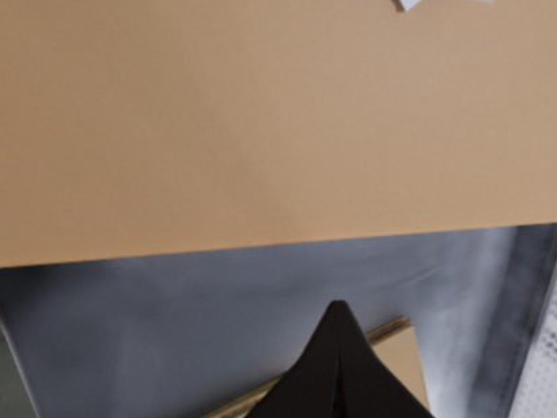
What is the depth value of the spot at (343, 167)?
Options: 0.109 m | 0.227 m | 0.475 m
Answer:
0.109 m
Is the flat brown mailer box at (218, 417) further back in the scene than the spot at (154, 73)?
Options: No | Yes
Answer:
Yes
closer one? the spot at (343, 31) / the spot at (485, 323)
Options: the spot at (485, 323) | the spot at (343, 31)
Answer:
the spot at (343, 31)
